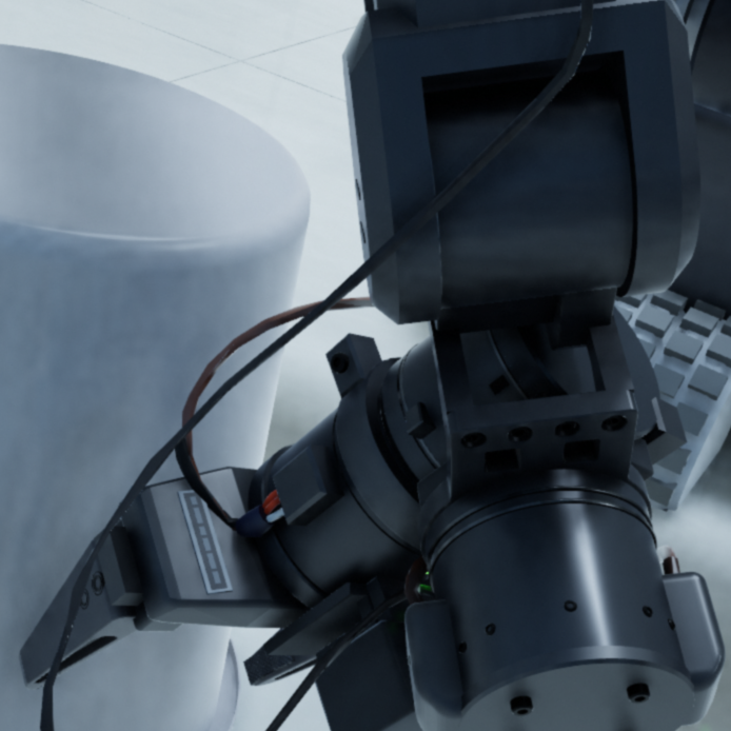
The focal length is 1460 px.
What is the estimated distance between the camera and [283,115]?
4.551ft

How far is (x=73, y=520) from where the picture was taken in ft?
1.558

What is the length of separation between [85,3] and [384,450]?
1.263m

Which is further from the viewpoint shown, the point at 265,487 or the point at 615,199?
the point at 265,487

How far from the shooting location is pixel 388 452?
0.399 meters

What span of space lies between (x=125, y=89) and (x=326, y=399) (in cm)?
37.2

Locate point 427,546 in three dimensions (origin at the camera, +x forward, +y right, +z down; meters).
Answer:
(0.375, 0.016, 0.047)

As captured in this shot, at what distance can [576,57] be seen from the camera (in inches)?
11.89

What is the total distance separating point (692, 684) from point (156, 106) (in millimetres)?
315

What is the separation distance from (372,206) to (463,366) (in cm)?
5.2

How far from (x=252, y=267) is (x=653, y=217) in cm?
18.2

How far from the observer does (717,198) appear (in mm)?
889

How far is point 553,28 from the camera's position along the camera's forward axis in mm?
319

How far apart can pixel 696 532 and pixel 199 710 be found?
1.320 feet

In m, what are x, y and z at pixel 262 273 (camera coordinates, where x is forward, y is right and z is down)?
(0.483, -0.034, -0.030)

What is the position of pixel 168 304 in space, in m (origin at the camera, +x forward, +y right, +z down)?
(0.455, -0.062, -0.019)

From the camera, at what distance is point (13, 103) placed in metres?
0.518

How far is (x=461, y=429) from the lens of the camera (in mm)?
342

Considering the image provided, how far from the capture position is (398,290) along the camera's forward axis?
1.074ft
